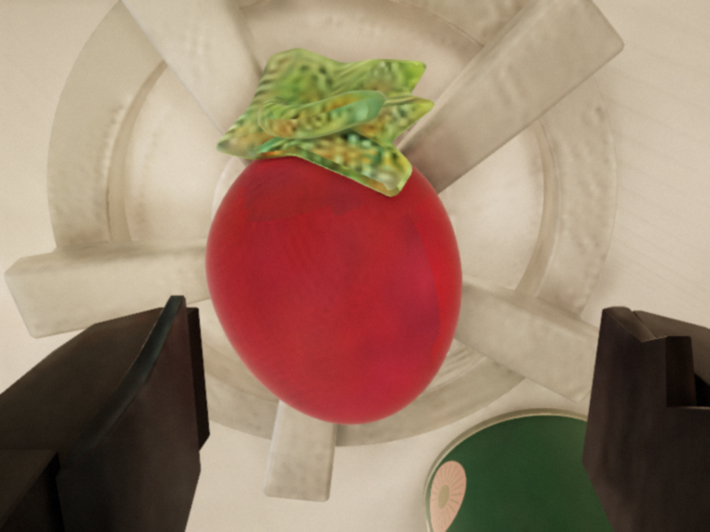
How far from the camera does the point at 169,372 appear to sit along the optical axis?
74 millimetres

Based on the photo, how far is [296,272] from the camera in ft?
0.346

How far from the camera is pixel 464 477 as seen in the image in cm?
18.2

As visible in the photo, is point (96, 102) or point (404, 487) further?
point (404, 487)

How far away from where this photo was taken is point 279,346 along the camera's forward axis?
4.38 inches

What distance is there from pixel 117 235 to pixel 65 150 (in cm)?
2.3

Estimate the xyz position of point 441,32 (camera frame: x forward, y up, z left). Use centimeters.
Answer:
(14.4, 5.0, -1.9)

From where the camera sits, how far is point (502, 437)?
184 millimetres

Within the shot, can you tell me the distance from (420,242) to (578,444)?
0.099m

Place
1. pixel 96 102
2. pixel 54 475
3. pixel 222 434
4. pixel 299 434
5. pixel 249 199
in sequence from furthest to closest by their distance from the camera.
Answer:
pixel 222 434 → pixel 299 434 → pixel 96 102 → pixel 249 199 → pixel 54 475

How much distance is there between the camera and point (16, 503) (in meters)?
0.047

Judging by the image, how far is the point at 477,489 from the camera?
0.175 metres

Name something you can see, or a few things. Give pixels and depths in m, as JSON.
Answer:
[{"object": "red vegetable", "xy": [306, 267], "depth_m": 0.105}]

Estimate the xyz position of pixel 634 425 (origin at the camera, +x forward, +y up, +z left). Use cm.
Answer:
(7.8, -1.9, -3.3)

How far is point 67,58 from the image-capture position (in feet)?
0.482

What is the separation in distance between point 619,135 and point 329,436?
0.099 metres

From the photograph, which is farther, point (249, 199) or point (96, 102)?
point (96, 102)

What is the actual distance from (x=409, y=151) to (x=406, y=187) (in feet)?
0.079
